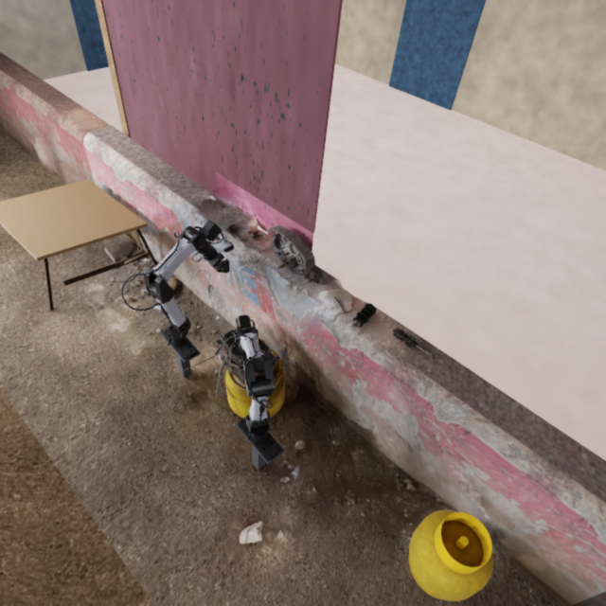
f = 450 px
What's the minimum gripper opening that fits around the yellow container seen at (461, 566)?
0.30 m
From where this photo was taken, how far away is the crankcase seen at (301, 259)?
1.90 m
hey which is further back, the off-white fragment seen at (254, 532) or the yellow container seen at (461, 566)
The off-white fragment
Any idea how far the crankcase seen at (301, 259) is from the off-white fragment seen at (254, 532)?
1.09 m
